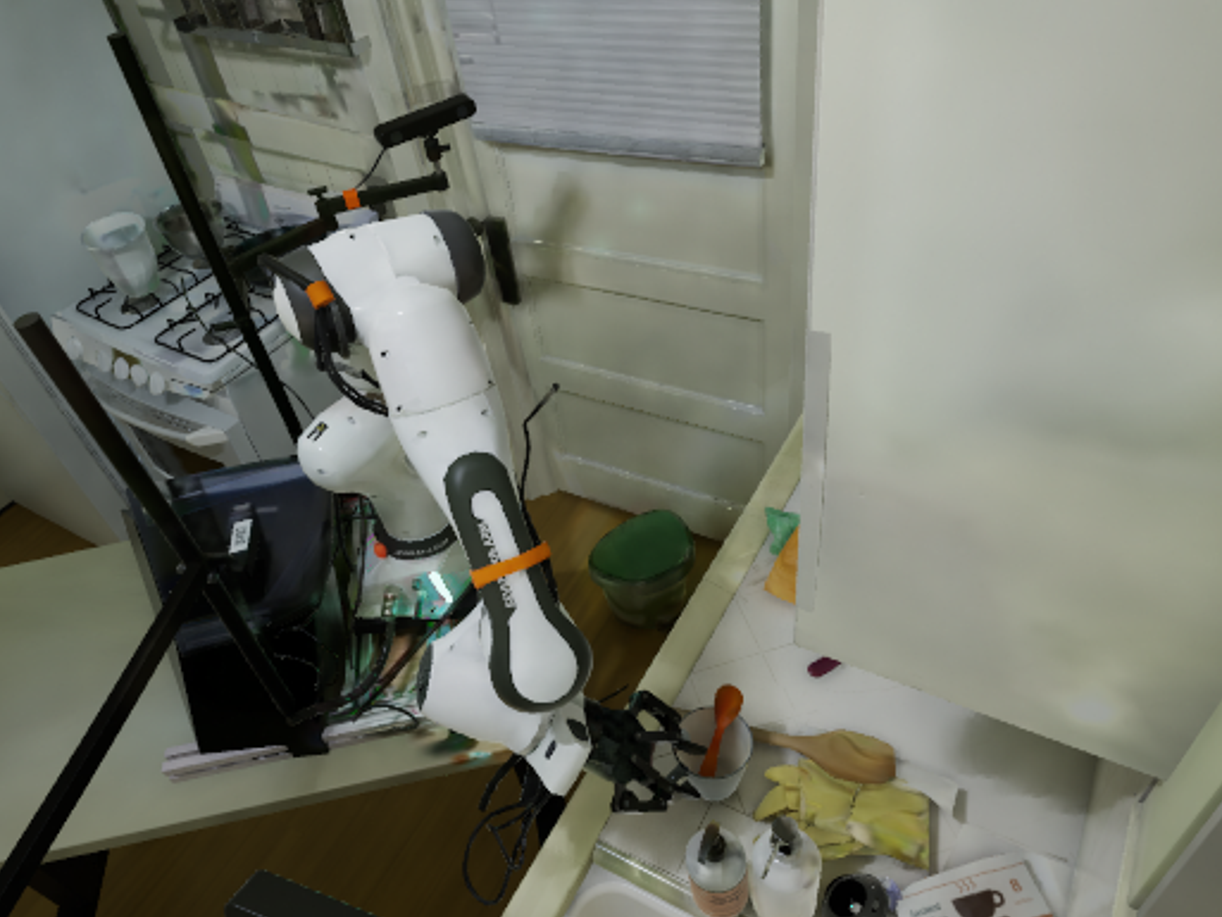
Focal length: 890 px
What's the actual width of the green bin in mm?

Approximately 275 mm

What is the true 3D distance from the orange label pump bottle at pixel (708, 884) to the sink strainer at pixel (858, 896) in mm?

Approximately 190 mm

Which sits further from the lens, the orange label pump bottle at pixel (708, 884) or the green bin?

The green bin

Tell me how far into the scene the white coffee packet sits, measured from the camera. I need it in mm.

Approximately 981 mm

